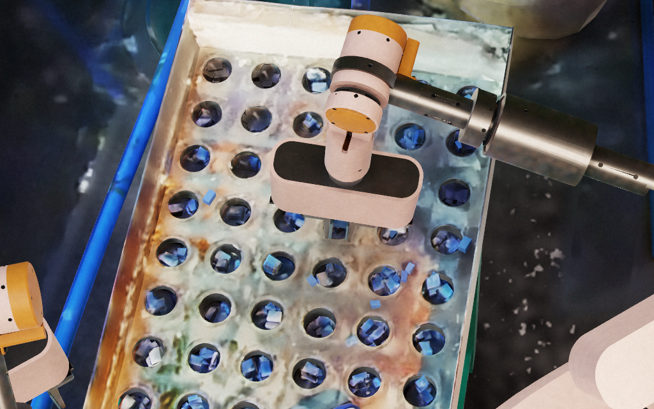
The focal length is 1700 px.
### Compute the depth of point (485, 254) in camera coordinates. A rough figure will do. Reply in plain English.
From where the picture was taken, point (485, 254) is about 2.7m away.

### Give me the range from the camera to the blue pipe at (89, 268). A rough figure will do. Reply in plain English.
In this image, the depth of the blue pipe at (89, 268) is roughly 1.9m.

### What is the distance between the camera and point (407, 133)? A rough figure will do. Reply in plain English.
By my estimate, point (407, 133) is 1.8m from the camera.

### Work out how far the blue pipe at (89, 268) is from point (235, 213). A rough figure will do. Reply in plain English.
The distance from the blue pipe at (89, 268) to point (235, 213) is 0.2m.

### the depth at point (290, 6)? A rough figure will do. Reply in plain English.
Point (290, 6) has a depth from the camera of 1.9m.

### If I'm looking through this camera, how far away is point (129, 384)? A rough figure will do. Reply in plain English.
The range from the camera to point (129, 384) is 1.7m.

